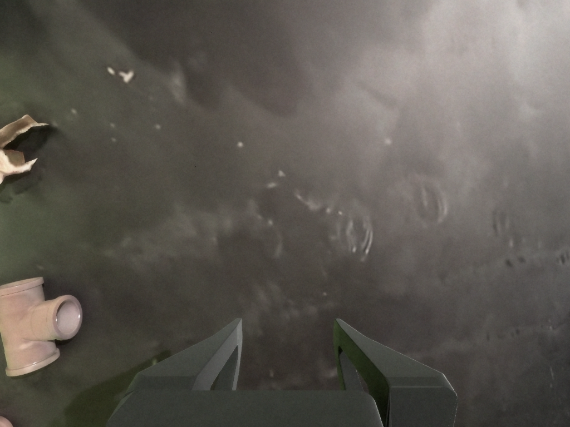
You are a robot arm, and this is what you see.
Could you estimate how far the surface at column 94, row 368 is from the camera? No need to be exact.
about 28 cm
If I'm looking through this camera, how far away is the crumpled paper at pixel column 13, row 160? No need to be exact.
about 26 cm
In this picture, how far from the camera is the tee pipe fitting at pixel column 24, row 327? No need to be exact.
about 24 cm
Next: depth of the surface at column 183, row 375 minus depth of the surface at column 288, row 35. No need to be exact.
about -17 cm
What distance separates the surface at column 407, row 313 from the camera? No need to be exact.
about 27 cm
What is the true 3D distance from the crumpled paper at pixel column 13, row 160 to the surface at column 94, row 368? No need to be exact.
about 19 cm
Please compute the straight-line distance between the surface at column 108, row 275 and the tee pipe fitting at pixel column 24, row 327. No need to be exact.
about 7 cm
